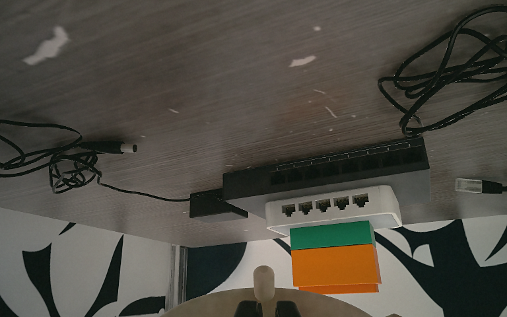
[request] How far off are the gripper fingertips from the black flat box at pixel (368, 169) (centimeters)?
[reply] 19.3
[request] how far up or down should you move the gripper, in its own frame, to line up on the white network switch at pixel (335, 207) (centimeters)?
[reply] 8.5 down
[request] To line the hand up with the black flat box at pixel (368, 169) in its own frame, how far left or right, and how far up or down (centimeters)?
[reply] 7.7 to the right; 5.5 down
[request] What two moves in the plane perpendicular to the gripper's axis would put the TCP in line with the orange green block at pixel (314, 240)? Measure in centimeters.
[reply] 4.1 to the right; 11.8 down
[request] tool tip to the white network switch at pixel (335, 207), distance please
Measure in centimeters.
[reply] 18.9
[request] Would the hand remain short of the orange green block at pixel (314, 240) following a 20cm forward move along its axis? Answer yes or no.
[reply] No.
